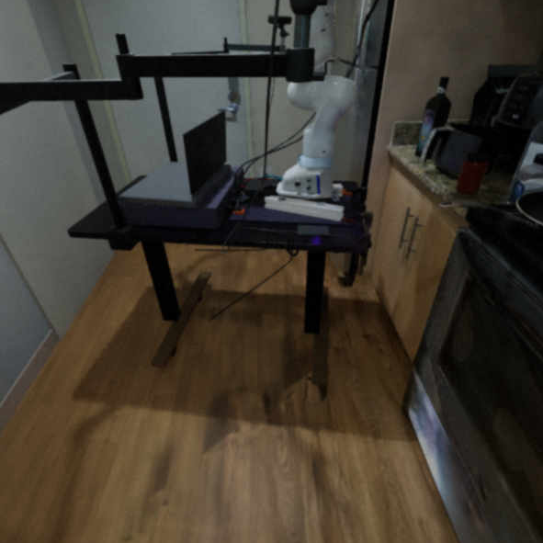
1. Is distance camera to pixel (492, 130) smaller than 2.3 meters? Answer yes or no.
Yes
2. Tell me which of the electronic equipment at (185, 189) and pixel (350, 31) is more distant from the lens.
Pixel (350, 31)
3. depth of pixel (171, 138)
1.56 meters
4. How far from the camera would you say pixel (471, 412) is?
0.97 meters
5. Distance of pixel (463, 355) from the lens?
0.99 meters
6. How far off is the electronic equipment at (185, 189) from pixel (471, 412)?
1.17 meters
7. Please report the distance between the lens and pixel (416, 269).
1.46 meters
8. What is the depth value of pixel (438, 280)?
1.28 meters
